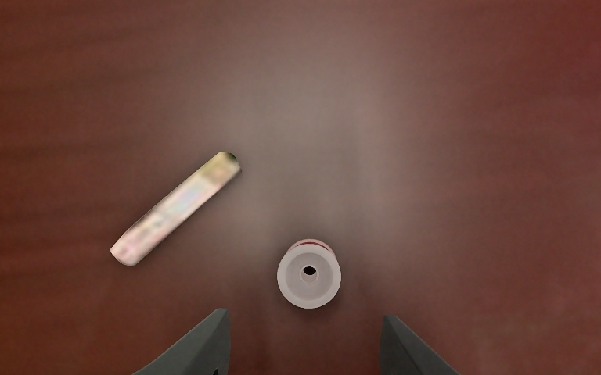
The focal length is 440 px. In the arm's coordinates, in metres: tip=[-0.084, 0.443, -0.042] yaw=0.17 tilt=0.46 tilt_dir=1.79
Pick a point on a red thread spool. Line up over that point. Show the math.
Red thread spool: at (306, 255)
Spot straight below the gripper: (308, 295)
Error right in the picture ≈ -0.002 m
Error up in the picture ≈ 0.014 m
Picture right, in the arm's axes = (cos(yaw), sin(yaw)) = (cos(0.17), sin(0.17)) = (0.986, 0.169)
Picture up, in the arm's axes = (-sin(yaw), cos(yaw)) = (-0.169, 0.986)
Move = error right × picture right + error up × picture up = -0.002 × (0.986, 0.169) + 0.014 × (-0.169, 0.986) = (-0.004, 0.013) m
New position = tip + move = (-0.084, 0.443) + (-0.004, 0.013) = (-0.088, 0.456) m
Distance to move = √((-0.004)² + 0.013²) = 0.014 m
Lined up before moving (within 0.02 m)? 0.014 < 0.02, so yes
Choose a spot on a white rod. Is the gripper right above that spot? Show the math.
White rod: at (223, 172)
Spot straight below the gripper: (308, 295)
Error right in the picture ≈ -0.037 m
Error up in the picture ≈ 0.045 m
Picture right, in the arm's axes = (cos(yaw), sin(yaw)) = (cos(0.17), sin(0.17)) = (0.986, 0.169)
Picture up, in the arm's axes = (-sin(yaw), cos(yaw)) = (-0.169, 0.986)
Move = error right × picture right + error up × picture up = -0.037 × (0.986, 0.169) + 0.045 × (-0.169, 0.986) = (-0.044, 0.038) m
New position = tip + move = (-0.084, 0.443) + (-0.044, 0.038) = (-0.128, 0.481) m
Distance to move = √((-0.044)² + 0.038²) = 0.058 m
Lined up (within 0.02 m)? 0.058 ≥ 0.02, so no
